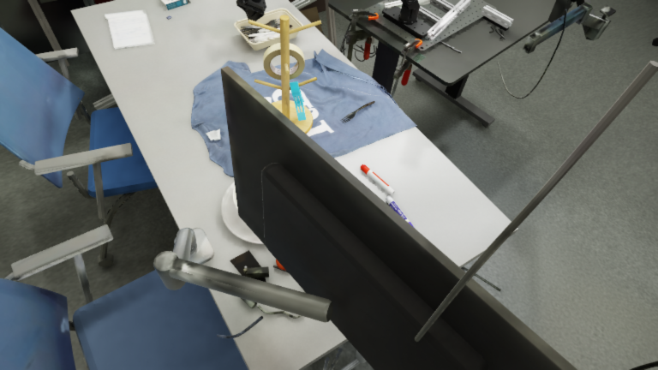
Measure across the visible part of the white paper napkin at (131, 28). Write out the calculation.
Real size ≈ 13.4 cm
Endpoints: (110, 31), (149, 26)
Size in pixels = √((149 − 110)² + (31 − 26)²) = 39 px
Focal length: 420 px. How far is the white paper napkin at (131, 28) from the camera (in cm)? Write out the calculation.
Depth = focal length × real size ÷ size in pixels = 420 × 13.4 ÷ 39 = 144.3 cm
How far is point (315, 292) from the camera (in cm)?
68.1
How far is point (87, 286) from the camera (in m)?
1.230
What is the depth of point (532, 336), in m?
0.402
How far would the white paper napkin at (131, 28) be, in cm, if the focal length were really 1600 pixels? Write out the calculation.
Depth = focal length × real size ÷ size in pixels = 1600 × 13.4 ÷ 39 = 549.7 cm
